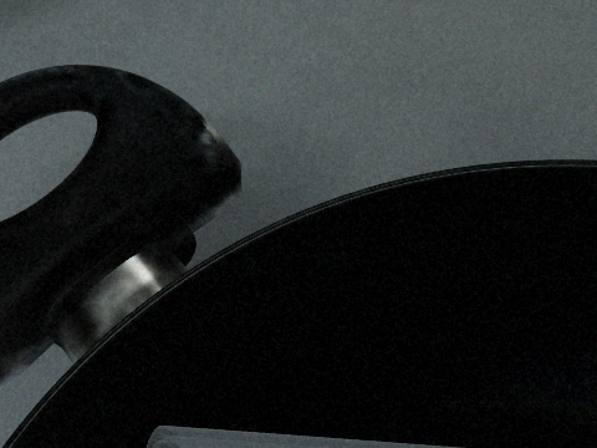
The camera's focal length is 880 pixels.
Point x=419, y=252 is at a depth of 21.4 cm.
The distance separating point x=67, y=197 and point x=309, y=259 is roughly 5.6 cm.
Of point x=544, y=133 and point x=72, y=183, the shallower in depth is point x=72, y=183.
The camera is separated from point x=309, y=259 by 20.2 cm.
